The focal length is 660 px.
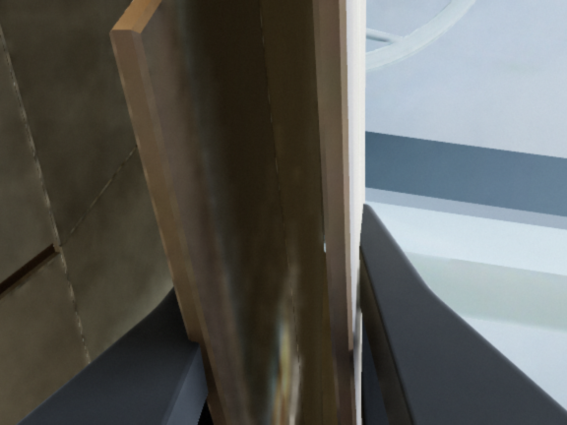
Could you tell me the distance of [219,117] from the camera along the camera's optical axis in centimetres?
8.0

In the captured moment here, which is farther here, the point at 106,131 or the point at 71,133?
the point at 106,131

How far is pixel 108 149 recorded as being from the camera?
0.694 ft

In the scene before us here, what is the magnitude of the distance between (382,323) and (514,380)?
0.054 ft

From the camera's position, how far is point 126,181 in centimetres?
22.8

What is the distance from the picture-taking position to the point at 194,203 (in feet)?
0.23

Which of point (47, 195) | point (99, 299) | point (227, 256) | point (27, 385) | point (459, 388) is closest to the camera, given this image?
point (459, 388)

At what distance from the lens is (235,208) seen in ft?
0.30

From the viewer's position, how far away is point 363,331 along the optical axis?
0.11 metres

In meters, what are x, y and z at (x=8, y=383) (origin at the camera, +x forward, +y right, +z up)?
(0.195, -0.079, -0.049)

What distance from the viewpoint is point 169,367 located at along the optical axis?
72mm

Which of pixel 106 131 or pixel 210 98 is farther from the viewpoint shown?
pixel 106 131

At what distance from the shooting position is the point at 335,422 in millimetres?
259

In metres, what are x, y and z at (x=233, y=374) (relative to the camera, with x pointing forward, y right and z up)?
(0.090, -0.007, -0.022)

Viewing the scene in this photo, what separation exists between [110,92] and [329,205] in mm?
159

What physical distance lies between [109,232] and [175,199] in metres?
0.17

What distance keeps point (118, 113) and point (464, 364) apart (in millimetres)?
170
